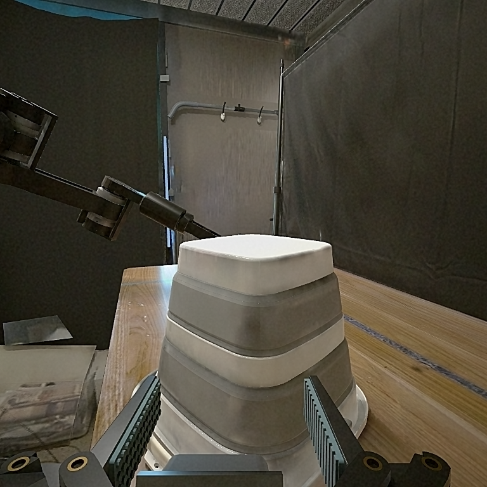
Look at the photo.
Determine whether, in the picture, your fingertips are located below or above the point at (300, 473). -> above
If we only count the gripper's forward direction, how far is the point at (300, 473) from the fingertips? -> 2.6 inches
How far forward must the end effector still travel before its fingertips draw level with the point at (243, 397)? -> 2.6 inches
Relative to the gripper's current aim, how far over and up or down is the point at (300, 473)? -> right 2.2 inches, then down 4.6 inches
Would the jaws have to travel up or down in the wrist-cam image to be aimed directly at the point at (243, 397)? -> down
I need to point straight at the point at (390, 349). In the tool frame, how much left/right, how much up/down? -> right 10.1 inches, then down 4.5 inches
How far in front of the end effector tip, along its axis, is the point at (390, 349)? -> 12.3 inches
